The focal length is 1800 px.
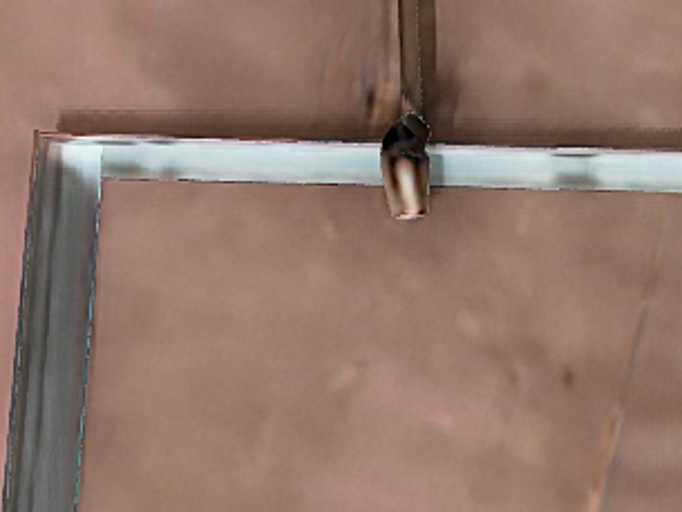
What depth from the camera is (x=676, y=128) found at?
0.679ft

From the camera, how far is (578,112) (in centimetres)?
20.8

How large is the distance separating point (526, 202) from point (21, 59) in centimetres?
6.2

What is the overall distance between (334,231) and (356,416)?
0.02 meters

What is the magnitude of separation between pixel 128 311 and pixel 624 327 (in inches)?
2.23

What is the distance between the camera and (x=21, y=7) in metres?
0.22

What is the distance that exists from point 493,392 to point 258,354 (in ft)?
0.09

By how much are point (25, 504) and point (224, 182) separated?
0.04 metres

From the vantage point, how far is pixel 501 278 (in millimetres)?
205

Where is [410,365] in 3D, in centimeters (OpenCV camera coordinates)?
(0.8, 1.2, 20.4)

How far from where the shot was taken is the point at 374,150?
208 mm

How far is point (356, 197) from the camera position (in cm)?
20.9

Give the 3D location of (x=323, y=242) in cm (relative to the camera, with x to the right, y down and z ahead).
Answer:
(-0.2, -0.2, 20.8)

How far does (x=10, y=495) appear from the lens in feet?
0.66

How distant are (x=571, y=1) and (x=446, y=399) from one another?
0.162 feet

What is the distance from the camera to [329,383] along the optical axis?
20.5cm

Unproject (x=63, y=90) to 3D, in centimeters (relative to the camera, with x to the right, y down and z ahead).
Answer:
(-3.2, -1.9, 21.5)

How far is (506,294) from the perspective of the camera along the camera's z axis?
0.20 meters
